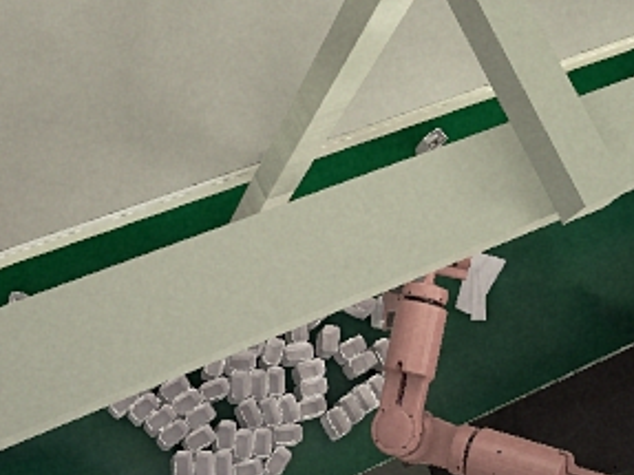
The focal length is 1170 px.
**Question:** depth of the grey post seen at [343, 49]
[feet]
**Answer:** 3.7 feet

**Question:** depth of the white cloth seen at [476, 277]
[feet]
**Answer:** 6.6 feet

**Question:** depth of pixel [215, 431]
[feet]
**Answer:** 6.0 feet

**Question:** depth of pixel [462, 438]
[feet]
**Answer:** 5.0 feet

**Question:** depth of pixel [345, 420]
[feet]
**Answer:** 6.1 feet

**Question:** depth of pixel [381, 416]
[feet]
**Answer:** 5.0 feet

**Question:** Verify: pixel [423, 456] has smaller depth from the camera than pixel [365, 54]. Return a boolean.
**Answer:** False

